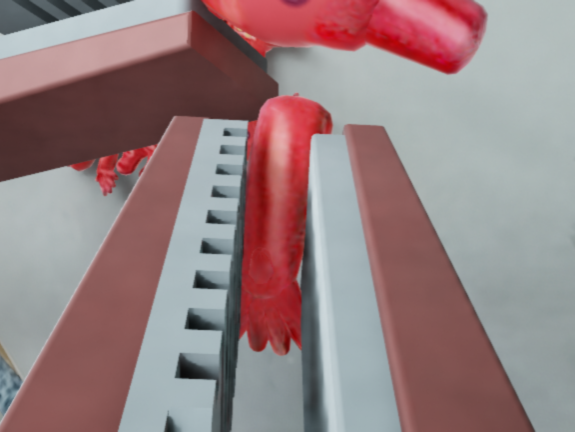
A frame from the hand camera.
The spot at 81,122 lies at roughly 8.7 cm from the camera.
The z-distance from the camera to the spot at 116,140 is 9.2 cm.
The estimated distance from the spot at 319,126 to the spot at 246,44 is 1.9 cm.
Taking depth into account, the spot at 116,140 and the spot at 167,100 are 1.3 cm apart.
